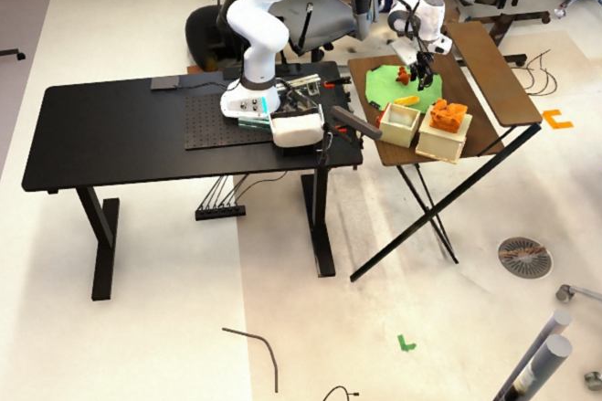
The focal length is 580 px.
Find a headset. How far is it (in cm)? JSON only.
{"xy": [311, 131], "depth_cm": 196.2}
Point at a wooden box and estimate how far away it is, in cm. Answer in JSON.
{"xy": [447, 145], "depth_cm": 199.1}
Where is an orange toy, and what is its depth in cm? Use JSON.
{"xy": [449, 120], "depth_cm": 192.8}
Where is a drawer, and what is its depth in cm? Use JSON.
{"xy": [396, 120], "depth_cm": 216.2}
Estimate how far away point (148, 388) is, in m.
2.300
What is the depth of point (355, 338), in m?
2.388
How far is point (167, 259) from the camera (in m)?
2.706
